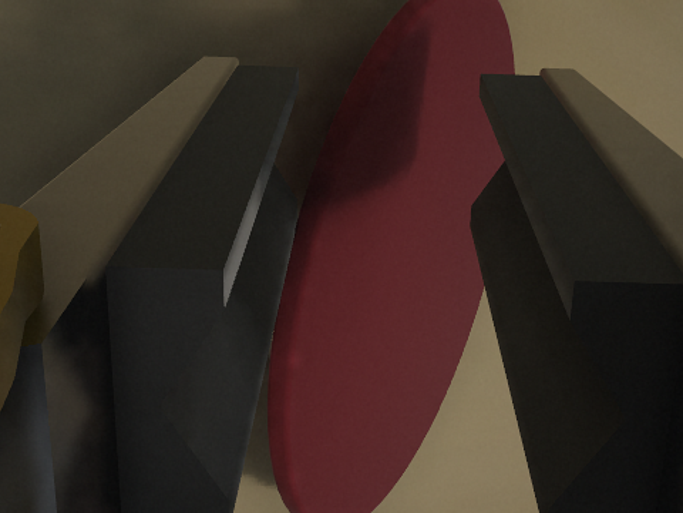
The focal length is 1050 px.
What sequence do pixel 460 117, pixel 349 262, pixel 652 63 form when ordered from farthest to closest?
pixel 652 63, pixel 460 117, pixel 349 262

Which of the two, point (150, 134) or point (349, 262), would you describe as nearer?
point (150, 134)

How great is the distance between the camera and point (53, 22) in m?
0.124

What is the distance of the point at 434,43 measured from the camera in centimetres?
15.1

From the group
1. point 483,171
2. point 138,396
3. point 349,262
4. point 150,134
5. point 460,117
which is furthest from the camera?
point 483,171

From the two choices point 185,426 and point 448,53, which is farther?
point 448,53

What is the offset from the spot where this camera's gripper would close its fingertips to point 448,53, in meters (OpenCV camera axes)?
(0.010, -0.017, 0.025)

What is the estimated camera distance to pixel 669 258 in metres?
0.071

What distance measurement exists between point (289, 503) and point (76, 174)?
8.3 cm

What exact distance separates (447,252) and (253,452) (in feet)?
0.158

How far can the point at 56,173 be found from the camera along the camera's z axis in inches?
5.12

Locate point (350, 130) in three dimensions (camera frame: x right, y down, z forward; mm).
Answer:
(1, -16, 133)

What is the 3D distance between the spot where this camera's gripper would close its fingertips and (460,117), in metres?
0.042

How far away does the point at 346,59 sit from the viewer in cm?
16.8

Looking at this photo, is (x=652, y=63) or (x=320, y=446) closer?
(x=320, y=446)

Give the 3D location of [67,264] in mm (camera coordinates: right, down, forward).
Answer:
(-17, 0, 65)

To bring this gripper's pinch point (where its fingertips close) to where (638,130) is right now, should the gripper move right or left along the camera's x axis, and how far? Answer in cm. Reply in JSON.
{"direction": "right", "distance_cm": 2.3}

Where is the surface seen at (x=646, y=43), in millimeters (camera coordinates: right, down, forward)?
(76, -53, 257)

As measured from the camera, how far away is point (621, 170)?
0.088m

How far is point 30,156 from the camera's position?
12.7 cm

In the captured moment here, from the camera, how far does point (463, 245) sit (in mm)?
193

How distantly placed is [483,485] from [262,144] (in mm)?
169

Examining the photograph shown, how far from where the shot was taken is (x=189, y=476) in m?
0.073

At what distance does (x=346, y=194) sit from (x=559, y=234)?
63 mm

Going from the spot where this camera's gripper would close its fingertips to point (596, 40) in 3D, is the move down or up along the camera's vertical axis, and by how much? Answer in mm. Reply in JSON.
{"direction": "up", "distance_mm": 36}
